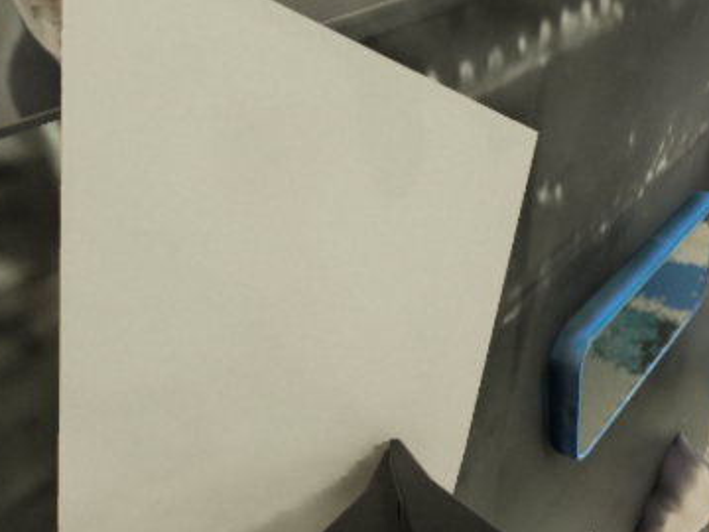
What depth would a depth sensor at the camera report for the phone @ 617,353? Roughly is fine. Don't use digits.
Nineteen centimetres.
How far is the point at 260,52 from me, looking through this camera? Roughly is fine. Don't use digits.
Eight centimetres.
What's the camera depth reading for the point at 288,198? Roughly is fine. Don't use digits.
Nine centimetres.
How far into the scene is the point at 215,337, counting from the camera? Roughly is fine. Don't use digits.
Eight centimetres.
